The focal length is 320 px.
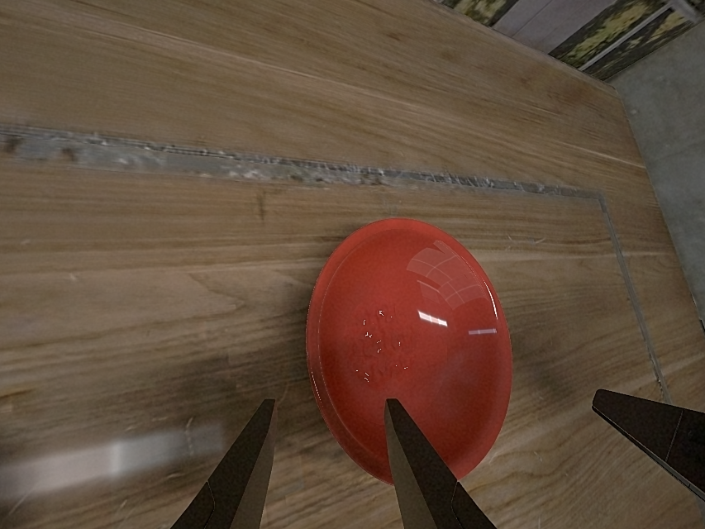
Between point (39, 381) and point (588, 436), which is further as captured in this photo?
point (588, 436)

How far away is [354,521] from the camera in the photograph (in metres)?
0.215

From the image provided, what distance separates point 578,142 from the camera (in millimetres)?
544

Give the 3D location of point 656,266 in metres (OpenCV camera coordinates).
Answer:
(0.496, 0.003, 0.577)

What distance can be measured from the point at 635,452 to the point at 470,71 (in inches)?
19.76

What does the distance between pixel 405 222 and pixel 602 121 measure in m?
0.604

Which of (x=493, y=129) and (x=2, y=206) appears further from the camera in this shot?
(x=493, y=129)

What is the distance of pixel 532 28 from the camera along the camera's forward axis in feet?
1.737

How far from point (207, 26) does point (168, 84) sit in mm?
67

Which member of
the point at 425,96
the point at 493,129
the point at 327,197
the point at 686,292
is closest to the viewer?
the point at 327,197

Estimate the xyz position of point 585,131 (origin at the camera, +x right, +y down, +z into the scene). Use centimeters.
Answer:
(37.9, -21.9, 56.7)

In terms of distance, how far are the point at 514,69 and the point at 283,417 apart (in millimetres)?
553

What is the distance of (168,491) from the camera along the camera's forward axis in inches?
6.54

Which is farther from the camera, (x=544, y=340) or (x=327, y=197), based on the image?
(x=544, y=340)

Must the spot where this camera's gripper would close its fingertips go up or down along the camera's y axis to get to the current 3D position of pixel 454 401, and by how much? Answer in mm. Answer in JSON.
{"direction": "down", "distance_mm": 48}

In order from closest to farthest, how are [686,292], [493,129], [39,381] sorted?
[39,381] → [493,129] → [686,292]

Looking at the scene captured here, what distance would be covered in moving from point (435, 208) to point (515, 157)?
7.14 inches

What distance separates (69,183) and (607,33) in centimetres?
80.6

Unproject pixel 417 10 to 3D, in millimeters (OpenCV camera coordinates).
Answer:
(77, -310, 402)

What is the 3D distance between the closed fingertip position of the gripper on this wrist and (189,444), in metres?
0.113

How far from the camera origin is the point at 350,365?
0.232 m

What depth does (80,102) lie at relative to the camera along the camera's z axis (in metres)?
0.186

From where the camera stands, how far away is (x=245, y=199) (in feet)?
0.749

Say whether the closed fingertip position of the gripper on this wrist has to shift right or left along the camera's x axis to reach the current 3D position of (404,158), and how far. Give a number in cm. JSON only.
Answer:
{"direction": "right", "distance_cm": 5.8}

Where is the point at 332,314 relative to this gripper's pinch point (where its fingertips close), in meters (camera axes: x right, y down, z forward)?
(-0.006, -0.018, 0.107)

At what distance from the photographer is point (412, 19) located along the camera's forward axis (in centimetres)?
39.2

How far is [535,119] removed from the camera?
48.9cm
